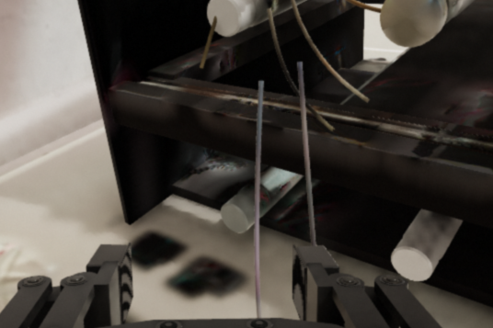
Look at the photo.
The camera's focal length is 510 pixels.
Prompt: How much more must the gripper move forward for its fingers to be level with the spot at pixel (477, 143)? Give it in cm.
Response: approx. 10.2 centimeters

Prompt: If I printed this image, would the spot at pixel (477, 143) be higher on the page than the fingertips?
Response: yes

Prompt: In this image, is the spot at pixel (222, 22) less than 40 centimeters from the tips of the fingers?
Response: yes

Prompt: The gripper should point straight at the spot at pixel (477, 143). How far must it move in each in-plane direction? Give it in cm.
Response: right 12.9 centimeters, up 2.1 centimeters

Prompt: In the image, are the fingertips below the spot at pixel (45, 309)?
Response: no

